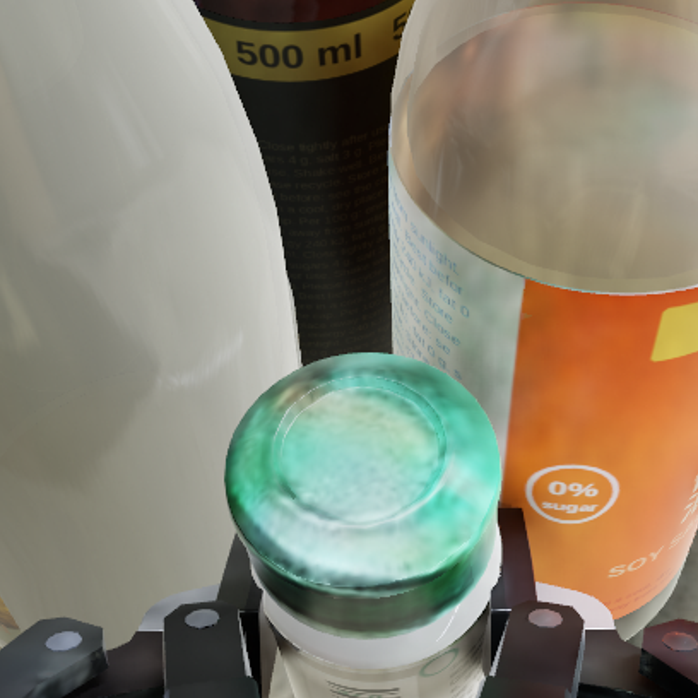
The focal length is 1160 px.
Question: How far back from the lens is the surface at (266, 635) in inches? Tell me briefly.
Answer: Maybe 7.6 in.

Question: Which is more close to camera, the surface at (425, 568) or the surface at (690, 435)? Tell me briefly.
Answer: The surface at (425, 568), by the look of it.

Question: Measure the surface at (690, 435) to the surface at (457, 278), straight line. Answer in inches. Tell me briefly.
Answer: approx 2.2 in

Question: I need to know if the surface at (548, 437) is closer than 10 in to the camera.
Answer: yes

